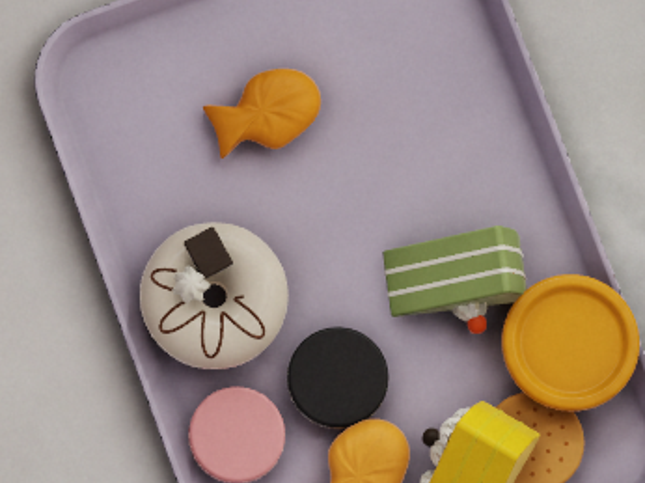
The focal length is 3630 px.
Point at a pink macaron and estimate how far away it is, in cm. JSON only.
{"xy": [247, 418], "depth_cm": 167.8}
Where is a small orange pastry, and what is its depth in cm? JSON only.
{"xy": [265, 112], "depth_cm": 169.6}
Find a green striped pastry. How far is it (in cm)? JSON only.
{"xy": [433, 276], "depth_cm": 168.2}
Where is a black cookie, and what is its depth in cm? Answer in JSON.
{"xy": [319, 388], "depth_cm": 168.0}
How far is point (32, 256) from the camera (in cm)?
170.3
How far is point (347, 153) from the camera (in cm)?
170.8
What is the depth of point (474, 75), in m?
1.71
